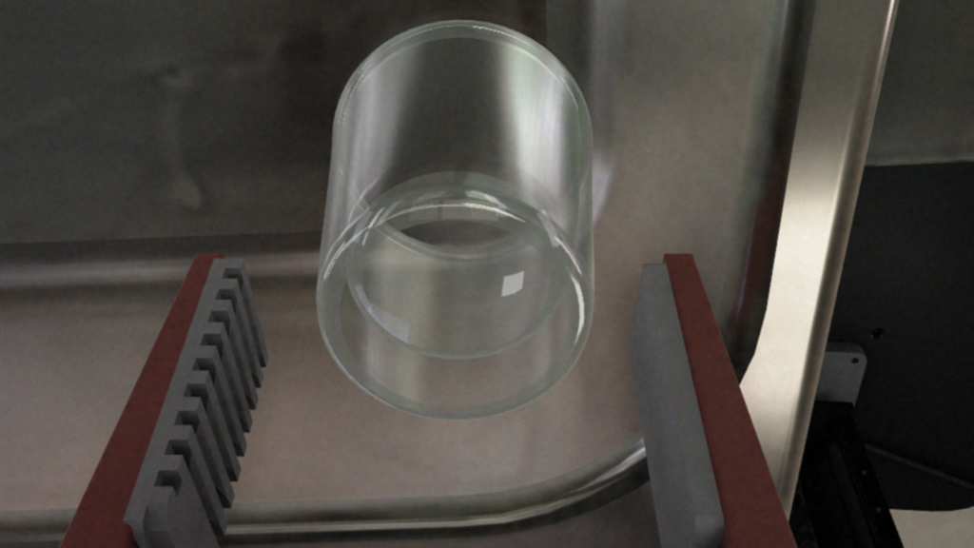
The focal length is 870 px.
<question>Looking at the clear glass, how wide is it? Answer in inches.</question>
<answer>Approximately 1.6 inches</answer>
